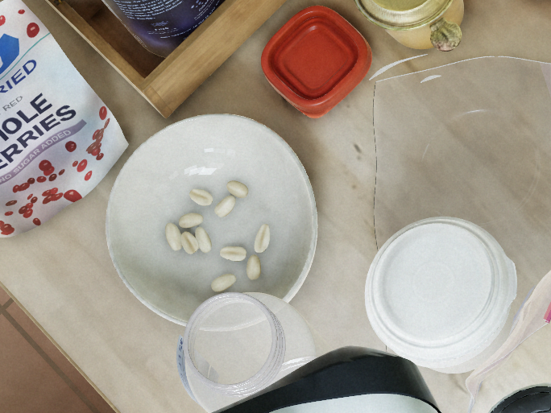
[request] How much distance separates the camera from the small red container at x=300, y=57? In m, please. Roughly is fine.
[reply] 2.1 m
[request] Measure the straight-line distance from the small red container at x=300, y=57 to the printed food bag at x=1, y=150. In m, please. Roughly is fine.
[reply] 0.2 m
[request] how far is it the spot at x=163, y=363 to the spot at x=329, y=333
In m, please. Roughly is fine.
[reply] 0.1 m
